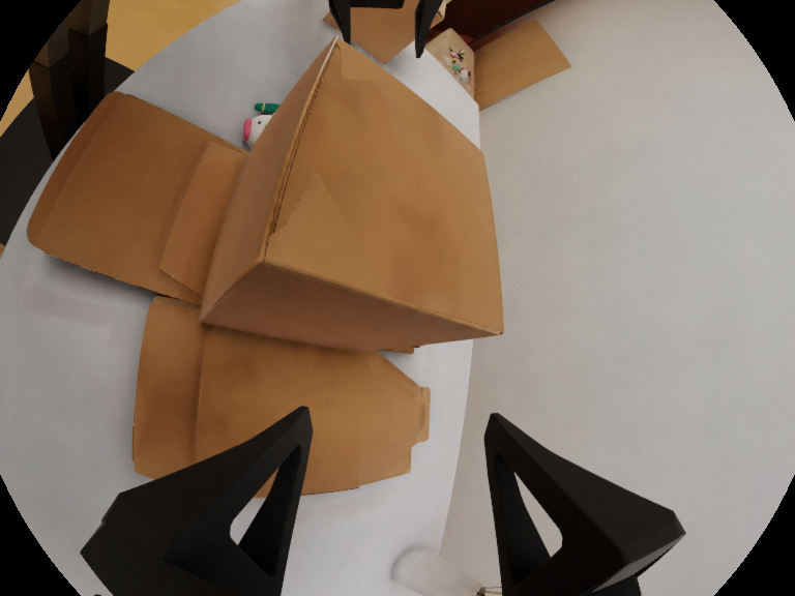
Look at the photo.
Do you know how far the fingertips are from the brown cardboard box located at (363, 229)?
approximately 78 mm
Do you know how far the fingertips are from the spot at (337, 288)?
approximately 55 mm
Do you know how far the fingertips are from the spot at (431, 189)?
approximately 122 mm
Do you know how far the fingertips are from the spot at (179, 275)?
approximately 194 mm
